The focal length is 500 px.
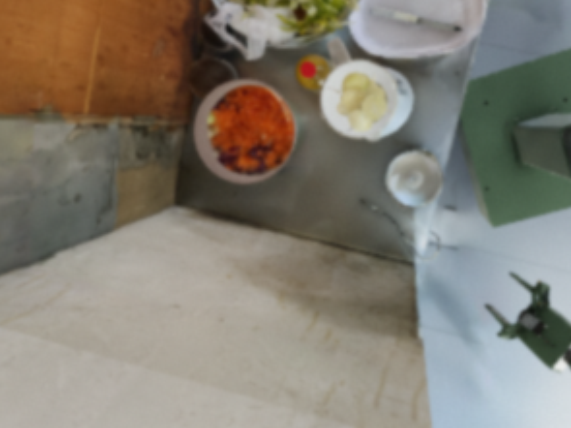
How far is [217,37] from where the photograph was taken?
4.222 ft

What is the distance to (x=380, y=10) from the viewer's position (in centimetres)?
123.2

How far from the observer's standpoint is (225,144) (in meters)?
1.327

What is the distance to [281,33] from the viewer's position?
3.977 feet

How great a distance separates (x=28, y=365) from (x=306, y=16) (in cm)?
93.0

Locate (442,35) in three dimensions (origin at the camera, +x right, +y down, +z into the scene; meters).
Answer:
(0.398, -0.451, 1.221)

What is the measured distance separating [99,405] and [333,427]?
0.267 metres

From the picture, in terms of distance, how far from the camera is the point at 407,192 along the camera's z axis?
4.317 feet

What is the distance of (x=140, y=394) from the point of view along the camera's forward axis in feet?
2.031

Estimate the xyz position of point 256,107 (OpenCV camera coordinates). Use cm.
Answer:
(-7.1, -27.5, 128.4)

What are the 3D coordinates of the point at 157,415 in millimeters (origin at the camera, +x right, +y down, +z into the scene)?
(-139, 221, 587)

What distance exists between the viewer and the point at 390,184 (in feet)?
4.289

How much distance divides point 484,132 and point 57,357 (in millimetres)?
1550

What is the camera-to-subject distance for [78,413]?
57.1 centimetres

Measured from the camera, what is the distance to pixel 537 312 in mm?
1056

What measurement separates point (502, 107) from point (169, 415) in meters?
1.565

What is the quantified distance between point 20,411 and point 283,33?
0.957 metres
